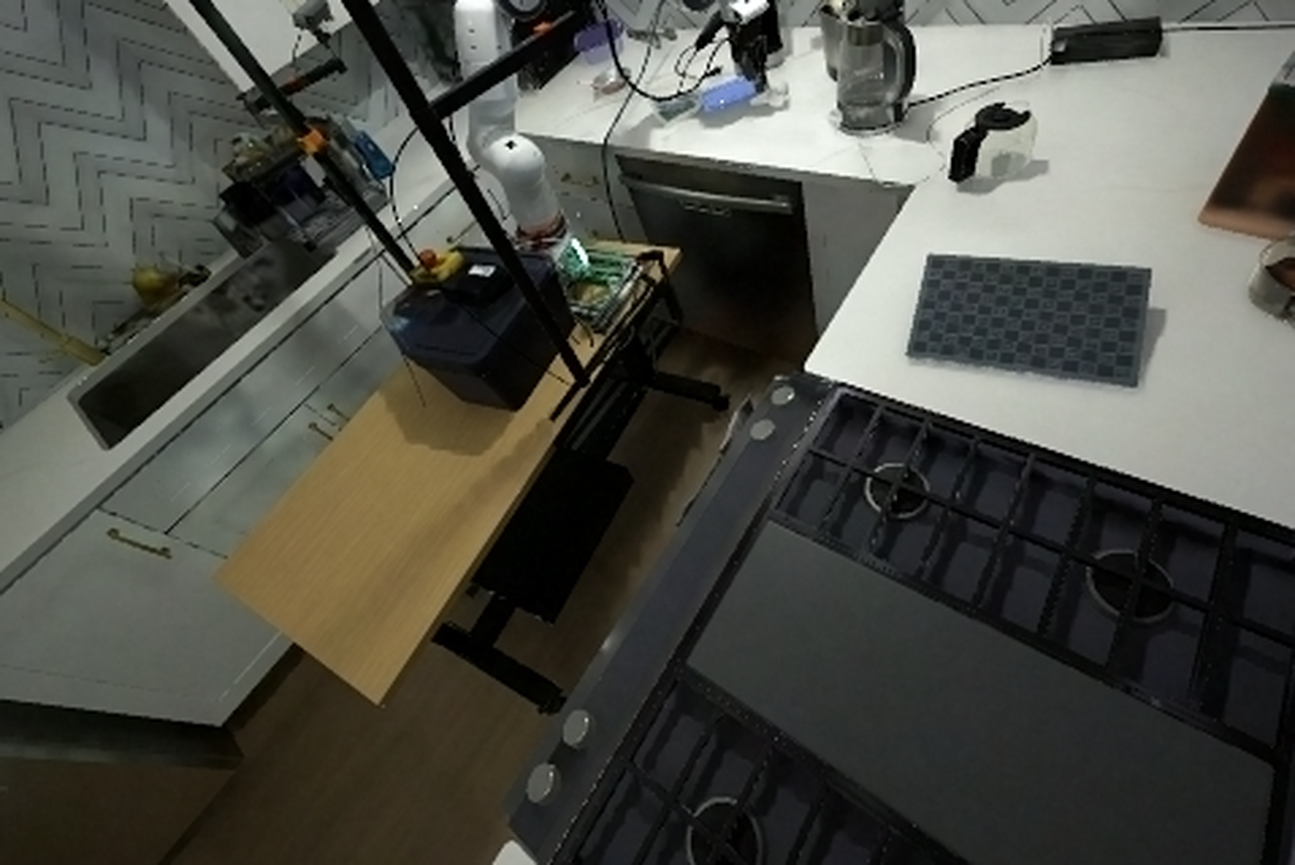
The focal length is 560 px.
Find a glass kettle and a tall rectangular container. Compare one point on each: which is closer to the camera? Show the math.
Glass kettle: pixel (876, 52), depth: about 114.0 cm
Tall rectangular container: pixel (1269, 169), depth: about 79.3 cm
Compare the depths: 79.3 < 114.0
Answer: tall rectangular container
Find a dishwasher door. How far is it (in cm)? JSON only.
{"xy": [724, 237], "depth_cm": 163.4}
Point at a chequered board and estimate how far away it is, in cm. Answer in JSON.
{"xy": [1093, 337], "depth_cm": 81.1}
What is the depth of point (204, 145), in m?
1.737
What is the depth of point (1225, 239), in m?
0.873
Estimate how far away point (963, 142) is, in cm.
102.2
